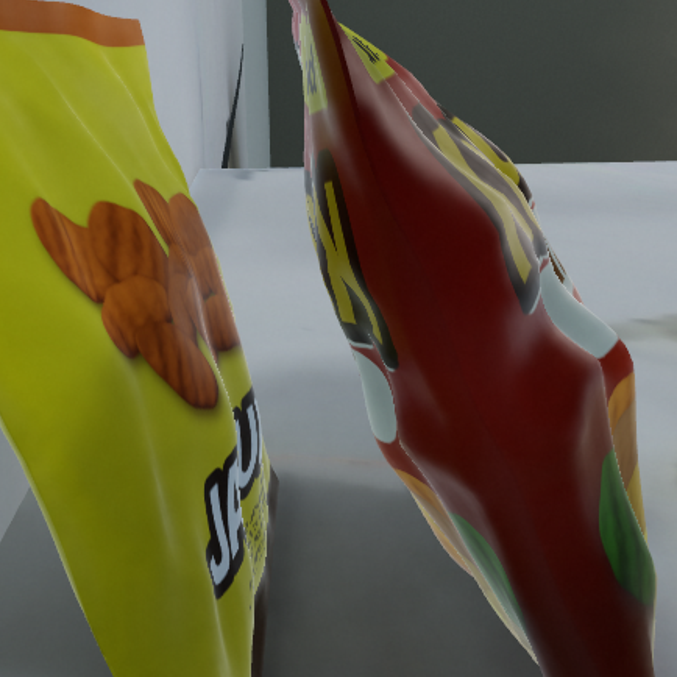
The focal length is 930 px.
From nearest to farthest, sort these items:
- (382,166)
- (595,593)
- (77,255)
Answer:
(382,166)
(595,593)
(77,255)

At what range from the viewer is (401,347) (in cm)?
10.9

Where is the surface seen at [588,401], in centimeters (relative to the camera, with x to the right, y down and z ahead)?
(3.2, 0.8, 12.3)

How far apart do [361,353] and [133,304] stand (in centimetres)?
4.1

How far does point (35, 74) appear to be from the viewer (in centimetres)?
15.3

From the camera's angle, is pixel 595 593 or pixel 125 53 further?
pixel 125 53

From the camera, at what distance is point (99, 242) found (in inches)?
5.87

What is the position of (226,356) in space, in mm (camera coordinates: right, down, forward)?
(-23, 4, 190)

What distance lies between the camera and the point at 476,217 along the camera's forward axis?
105 mm

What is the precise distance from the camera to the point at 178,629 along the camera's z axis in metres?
0.140

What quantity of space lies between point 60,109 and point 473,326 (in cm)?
8.7

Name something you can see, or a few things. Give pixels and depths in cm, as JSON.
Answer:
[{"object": "red snack bag", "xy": [509, 322], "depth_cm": 10.8}]

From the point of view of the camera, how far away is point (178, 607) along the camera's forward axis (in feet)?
0.460

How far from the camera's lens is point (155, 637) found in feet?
0.438

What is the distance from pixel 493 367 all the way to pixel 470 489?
0.019 m

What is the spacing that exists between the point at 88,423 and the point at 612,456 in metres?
0.073

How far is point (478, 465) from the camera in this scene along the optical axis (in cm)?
11.2
